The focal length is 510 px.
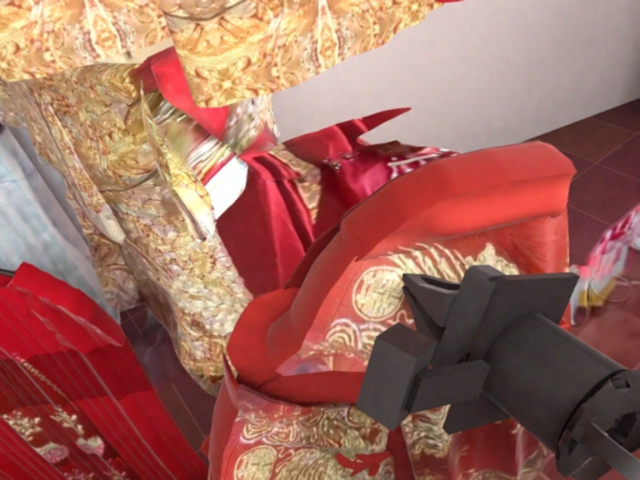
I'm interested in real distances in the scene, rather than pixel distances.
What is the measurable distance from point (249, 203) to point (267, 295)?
372 millimetres

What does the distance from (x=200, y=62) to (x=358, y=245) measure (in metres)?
0.289

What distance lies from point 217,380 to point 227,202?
462 millimetres

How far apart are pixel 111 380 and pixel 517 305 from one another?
0.657 meters

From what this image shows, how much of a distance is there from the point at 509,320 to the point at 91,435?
0.802 meters

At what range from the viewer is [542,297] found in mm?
289

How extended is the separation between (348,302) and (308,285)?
0.042 metres

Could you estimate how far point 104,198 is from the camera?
770 millimetres

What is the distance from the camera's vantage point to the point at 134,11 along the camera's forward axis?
597 millimetres

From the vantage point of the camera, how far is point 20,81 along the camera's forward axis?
0.704 meters

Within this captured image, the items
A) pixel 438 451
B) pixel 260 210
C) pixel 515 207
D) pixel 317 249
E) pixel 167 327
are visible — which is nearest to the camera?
pixel 515 207

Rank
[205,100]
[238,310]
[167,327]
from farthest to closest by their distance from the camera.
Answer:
1. [167,327]
2. [238,310]
3. [205,100]

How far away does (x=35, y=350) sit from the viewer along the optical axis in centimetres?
71.0

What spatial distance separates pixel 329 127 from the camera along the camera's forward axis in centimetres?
73.6

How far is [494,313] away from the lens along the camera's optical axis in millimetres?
272

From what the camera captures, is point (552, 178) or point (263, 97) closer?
point (552, 178)

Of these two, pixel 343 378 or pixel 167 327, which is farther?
pixel 167 327

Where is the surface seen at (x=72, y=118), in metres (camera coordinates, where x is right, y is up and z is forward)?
(-0.333, 0.163, 0.686)

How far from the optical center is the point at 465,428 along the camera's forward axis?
307 millimetres

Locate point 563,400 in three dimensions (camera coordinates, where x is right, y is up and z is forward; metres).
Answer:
(0.117, -0.077, 0.245)

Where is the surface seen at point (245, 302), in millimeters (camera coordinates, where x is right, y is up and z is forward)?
(-127, -107, 870)

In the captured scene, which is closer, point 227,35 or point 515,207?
point 515,207

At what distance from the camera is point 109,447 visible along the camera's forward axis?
89.3cm
